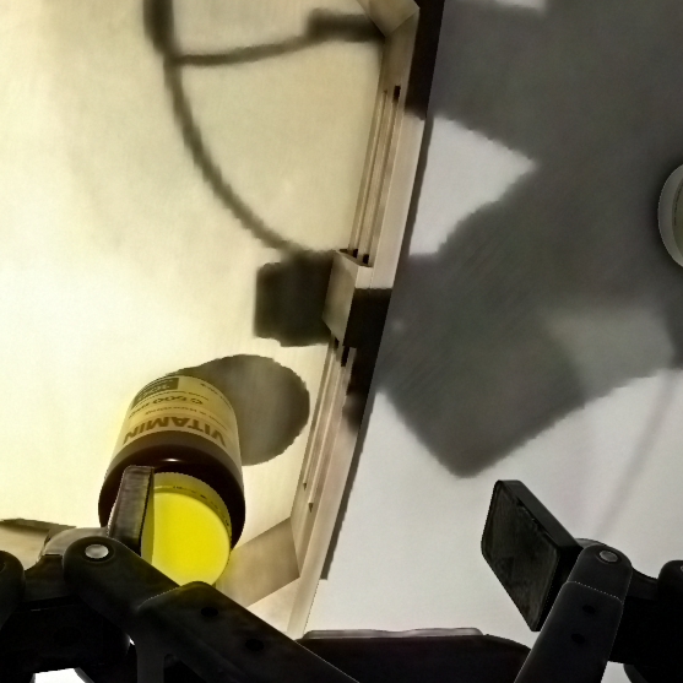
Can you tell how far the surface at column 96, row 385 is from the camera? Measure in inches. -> 11.2 inches from the camera.
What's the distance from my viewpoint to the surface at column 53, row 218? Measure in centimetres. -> Approximately 26.4 centimetres.
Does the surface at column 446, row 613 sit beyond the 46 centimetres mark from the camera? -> no
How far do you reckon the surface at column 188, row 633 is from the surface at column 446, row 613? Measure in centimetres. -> Best guess: 30.6 centimetres.
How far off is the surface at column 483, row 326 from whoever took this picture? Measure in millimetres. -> The camera is 316 millimetres from the surface at column 483, row 326.
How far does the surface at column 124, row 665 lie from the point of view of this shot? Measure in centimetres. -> Approximately 10.7 centimetres.
